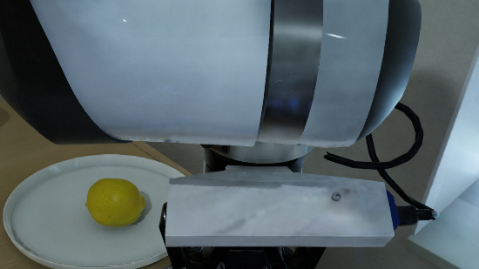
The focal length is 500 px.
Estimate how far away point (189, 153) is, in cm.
99.6
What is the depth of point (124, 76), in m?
0.186
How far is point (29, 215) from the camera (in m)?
0.691
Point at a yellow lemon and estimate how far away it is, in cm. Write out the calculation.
Location: (118, 204)
Edge pixels: (85, 202), (146, 202)
Span in pixels = 146 - 85 = 61 px
Physical span ≈ 8.0 cm
Depth = focal length * physical span / span in pixels = 500 * 8.0 / 61 = 65.6 cm
